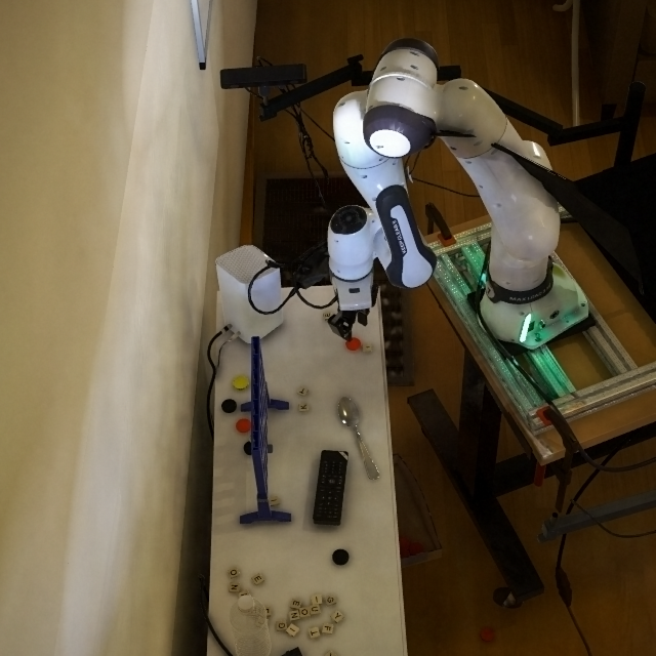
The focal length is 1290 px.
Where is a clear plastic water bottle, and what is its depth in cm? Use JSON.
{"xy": [252, 643], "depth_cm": 223.7}
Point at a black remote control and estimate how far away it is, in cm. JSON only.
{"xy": [335, 482], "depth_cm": 251.8}
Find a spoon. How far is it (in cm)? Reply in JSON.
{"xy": [351, 420], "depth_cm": 263.5}
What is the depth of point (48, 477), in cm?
145.9
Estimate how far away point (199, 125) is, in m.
2.853
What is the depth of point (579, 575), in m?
3.088
